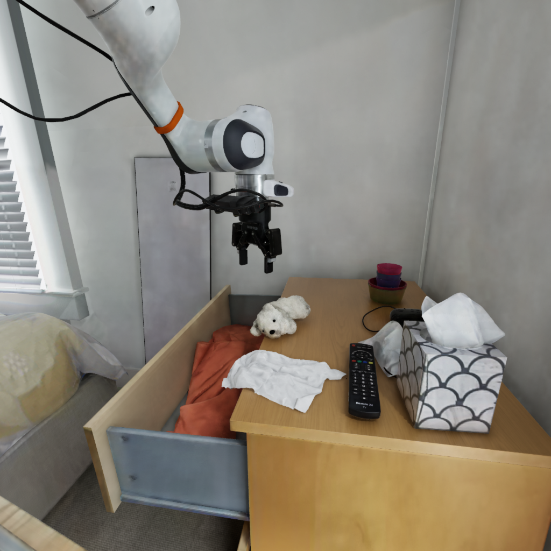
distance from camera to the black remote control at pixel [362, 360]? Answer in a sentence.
As far as I can tell, the black remote control at pixel [362, 360] is 614 millimetres from the camera.
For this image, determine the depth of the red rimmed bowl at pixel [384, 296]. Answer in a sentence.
The z-distance from the camera to the red rimmed bowl at pixel [384, 296] is 951 millimetres.
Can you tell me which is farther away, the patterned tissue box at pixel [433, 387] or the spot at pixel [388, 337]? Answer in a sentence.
Looking at the patterned tissue box at pixel [433, 387] and the spot at pixel [388, 337], the one further back is the spot at pixel [388, 337].
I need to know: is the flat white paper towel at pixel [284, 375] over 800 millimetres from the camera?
No.
